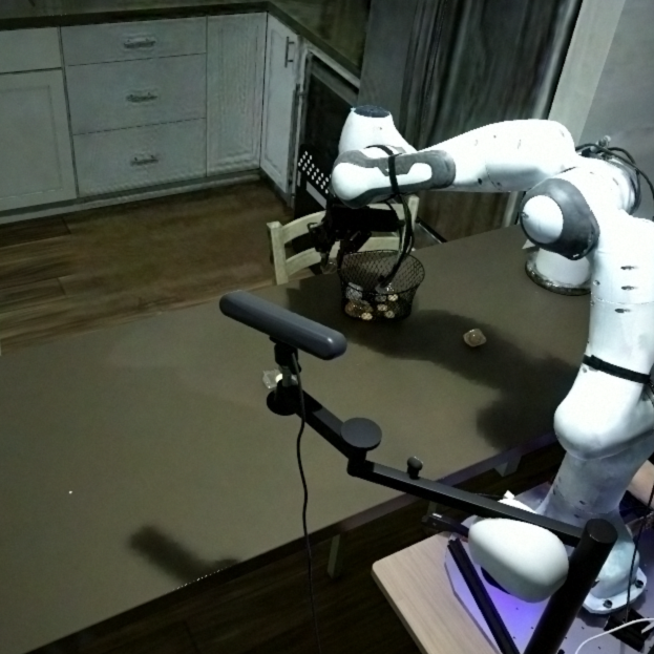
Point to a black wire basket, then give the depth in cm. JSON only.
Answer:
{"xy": [406, 312], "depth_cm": 177.3}

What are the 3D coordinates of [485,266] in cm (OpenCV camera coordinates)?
(40.0, -15.4, 199.1)

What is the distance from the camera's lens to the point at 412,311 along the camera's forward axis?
1813mm

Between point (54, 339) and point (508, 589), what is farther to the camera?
point (54, 339)

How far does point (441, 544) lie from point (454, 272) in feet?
2.415

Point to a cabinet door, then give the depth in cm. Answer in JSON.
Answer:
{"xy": [285, 61], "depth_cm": 332.4}

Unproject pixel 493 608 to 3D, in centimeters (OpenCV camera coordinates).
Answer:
(28.2, 47.6, 133.3)

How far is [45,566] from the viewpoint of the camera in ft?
3.984

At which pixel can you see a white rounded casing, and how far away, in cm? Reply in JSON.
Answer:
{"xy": [529, 578], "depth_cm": 84.6}

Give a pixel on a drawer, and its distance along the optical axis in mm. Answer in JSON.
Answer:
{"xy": [139, 41], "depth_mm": 3206}

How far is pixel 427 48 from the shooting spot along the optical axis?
87.69 inches

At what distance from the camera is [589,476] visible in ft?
4.174

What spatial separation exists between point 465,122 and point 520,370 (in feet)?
2.933

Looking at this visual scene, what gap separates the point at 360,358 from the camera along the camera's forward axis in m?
1.667

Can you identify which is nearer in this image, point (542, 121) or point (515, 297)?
point (542, 121)

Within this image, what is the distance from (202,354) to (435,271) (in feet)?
2.118

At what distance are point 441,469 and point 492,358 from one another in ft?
1.179

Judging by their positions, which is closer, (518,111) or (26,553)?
(26,553)

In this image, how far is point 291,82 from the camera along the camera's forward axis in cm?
339.8

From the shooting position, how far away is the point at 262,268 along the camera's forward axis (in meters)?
3.470

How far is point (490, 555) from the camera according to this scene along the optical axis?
868 mm
